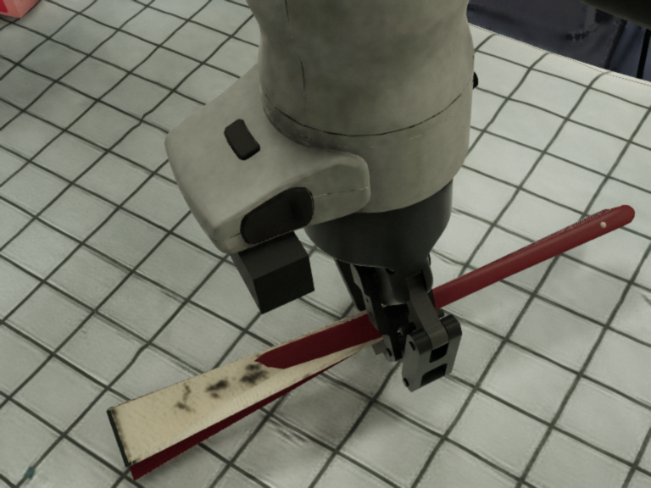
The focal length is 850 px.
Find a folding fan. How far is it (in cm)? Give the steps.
Location: (139, 424)
Opposite edges: (118, 446), (342, 318)
Size in pixels = sqrt((342 - 118)^2 + (446 - 318)^2) = 258 px
True size: about 13.9 cm
Depth = focal length * true size / size in pixels = 850 * 13.9 / 258 = 45.8 cm
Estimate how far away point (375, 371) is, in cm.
51.4
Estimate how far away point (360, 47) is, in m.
0.291
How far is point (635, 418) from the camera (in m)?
0.481
